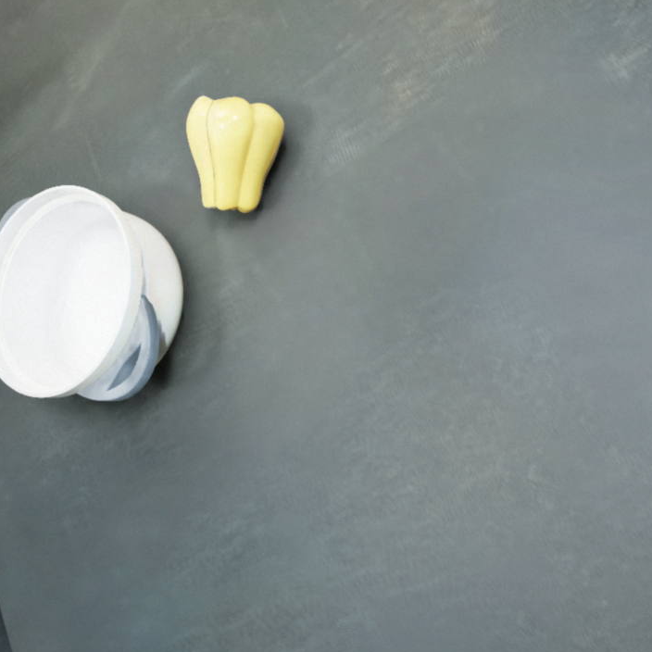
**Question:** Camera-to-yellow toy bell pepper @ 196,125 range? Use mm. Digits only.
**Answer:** 310

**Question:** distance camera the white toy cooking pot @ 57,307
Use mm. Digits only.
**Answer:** 394

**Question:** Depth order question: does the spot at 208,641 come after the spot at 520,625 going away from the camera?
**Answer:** yes

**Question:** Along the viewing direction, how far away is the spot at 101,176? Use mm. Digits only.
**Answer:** 401

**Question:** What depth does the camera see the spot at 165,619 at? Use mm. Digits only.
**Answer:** 340

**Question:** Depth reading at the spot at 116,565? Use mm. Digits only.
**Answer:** 358

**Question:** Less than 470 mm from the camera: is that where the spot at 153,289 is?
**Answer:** yes

